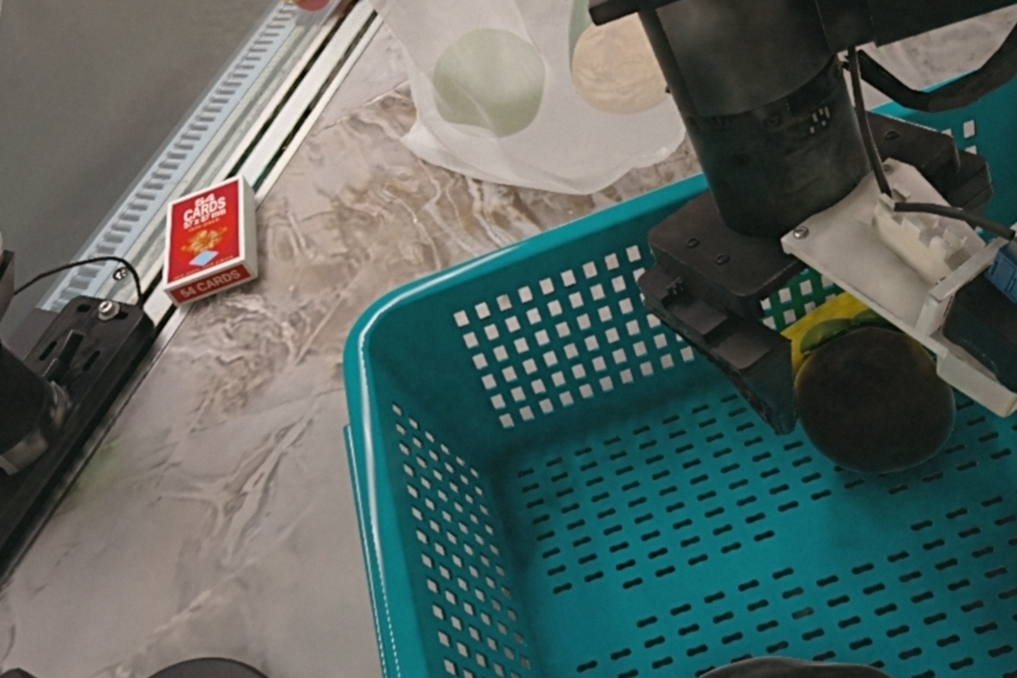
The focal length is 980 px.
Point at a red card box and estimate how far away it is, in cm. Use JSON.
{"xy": [208, 224], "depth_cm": 67.3}
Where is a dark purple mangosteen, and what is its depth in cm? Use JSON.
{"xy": [892, 383], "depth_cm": 39.9}
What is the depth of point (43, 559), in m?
0.55
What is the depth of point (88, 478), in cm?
58.1
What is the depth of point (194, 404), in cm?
59.4
